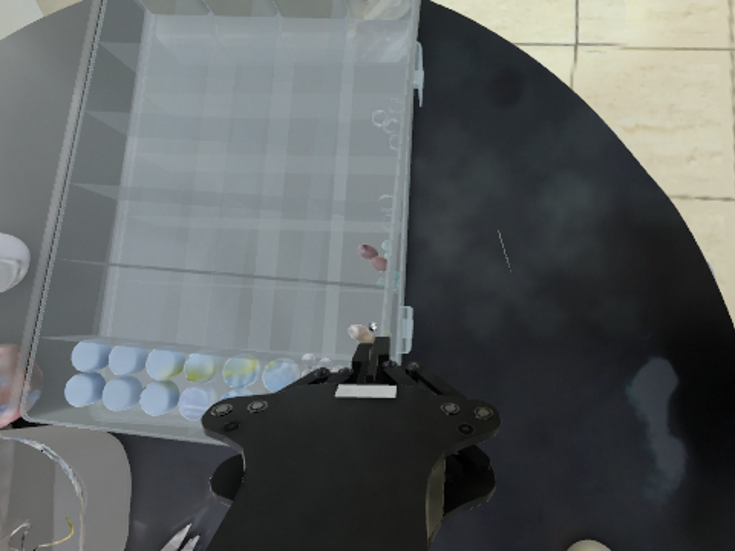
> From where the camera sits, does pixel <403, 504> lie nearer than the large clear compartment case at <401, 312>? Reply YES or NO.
YES.
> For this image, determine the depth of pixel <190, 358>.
24.9 centimetres.
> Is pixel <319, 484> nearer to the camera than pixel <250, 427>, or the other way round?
Pixel <319, 484>.
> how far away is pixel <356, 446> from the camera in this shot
9.4 centimetres.
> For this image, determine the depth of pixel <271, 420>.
10.7 centimetres.
